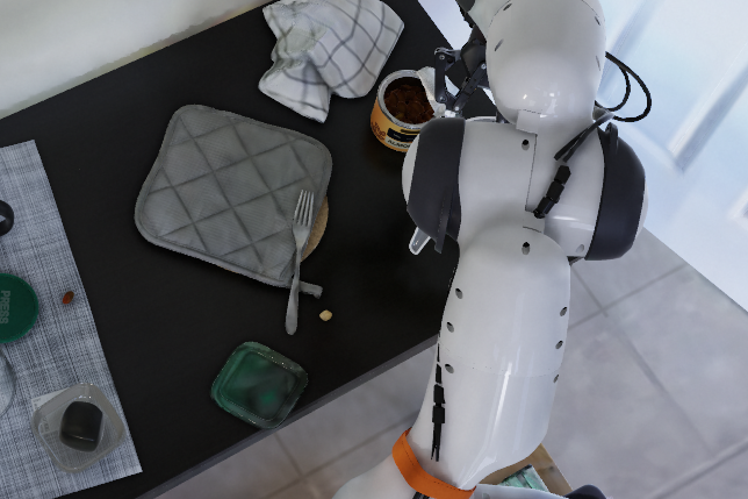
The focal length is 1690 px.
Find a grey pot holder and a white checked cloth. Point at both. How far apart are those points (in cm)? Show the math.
Grey pot holder: at (211, 199), depth: about 205.1 cm
White checked cloth: at (317, 54), depth: about 212.5 cm
Gap across the image: about 22.4 cm
Depth gap = 212.5 - 205.1 = 7.4 cm
Total distance = sqrt(gap across the image^2 + depth gap^2) = sqrt(22.4^2 + 7.4^2) = 23.6 cm
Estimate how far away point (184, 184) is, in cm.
205.4
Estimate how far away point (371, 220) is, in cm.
209.5
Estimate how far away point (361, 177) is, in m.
2.120
